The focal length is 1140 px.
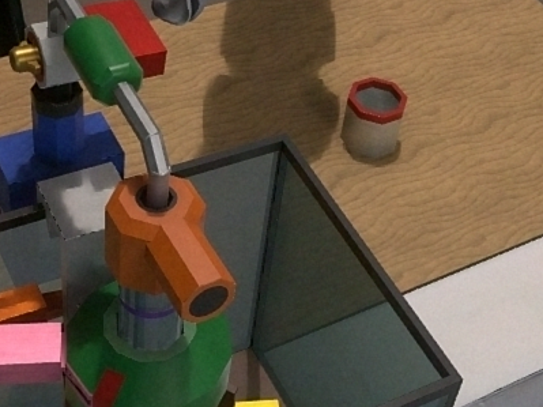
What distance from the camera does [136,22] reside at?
453 millimetres

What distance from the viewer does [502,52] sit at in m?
0.818

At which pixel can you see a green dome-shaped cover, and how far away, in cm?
[170,379], 42.0 cm

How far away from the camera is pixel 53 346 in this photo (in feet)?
1.410

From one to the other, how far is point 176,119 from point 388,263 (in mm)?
171

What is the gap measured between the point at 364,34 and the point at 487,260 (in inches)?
8.51

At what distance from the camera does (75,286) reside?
0.465m

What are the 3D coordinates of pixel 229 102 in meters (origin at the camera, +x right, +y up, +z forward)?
(-0.028, 0.066, 0.751)

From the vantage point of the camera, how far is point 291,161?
497mm

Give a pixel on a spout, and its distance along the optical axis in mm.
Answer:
(134, 260), 383 mm

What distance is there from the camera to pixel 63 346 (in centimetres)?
43.6

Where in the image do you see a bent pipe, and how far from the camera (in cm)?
[106,66], 38.1 cm

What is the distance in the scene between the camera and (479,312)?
2.139ft

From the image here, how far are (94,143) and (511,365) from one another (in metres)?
0.276

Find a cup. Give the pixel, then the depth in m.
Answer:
(379,123), 0.707 m

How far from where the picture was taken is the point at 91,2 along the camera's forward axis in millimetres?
2010

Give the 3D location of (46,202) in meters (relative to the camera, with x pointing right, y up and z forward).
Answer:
(-0.088, 0.001, 0.454)

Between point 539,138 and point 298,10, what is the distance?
0.200 metres
